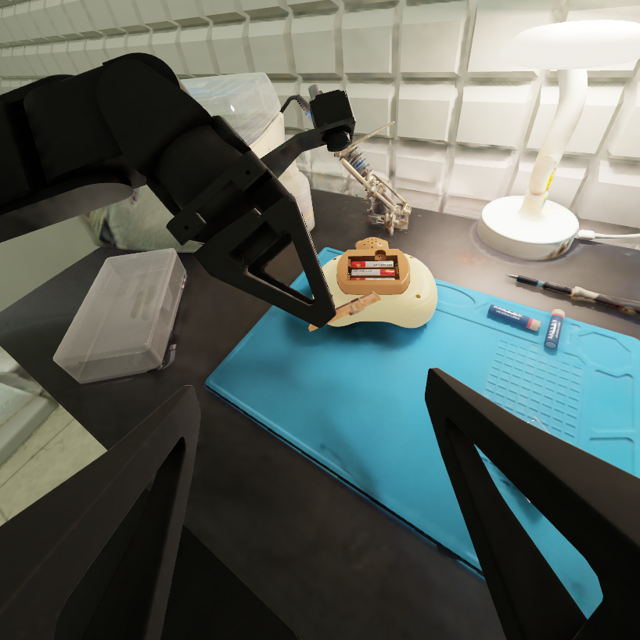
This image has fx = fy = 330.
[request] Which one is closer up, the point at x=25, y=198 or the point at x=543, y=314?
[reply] point at x=25, y=198
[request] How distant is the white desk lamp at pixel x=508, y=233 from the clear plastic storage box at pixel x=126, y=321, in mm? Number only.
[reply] 428
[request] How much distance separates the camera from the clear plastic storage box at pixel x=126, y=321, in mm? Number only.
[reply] 332
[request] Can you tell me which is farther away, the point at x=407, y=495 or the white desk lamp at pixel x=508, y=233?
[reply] white desk lamp at pixel x=508, y=233
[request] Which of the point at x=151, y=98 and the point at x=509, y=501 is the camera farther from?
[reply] point at x=509, y=501
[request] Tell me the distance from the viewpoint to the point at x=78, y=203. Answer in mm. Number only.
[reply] 219
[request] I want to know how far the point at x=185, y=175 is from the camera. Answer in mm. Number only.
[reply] 188
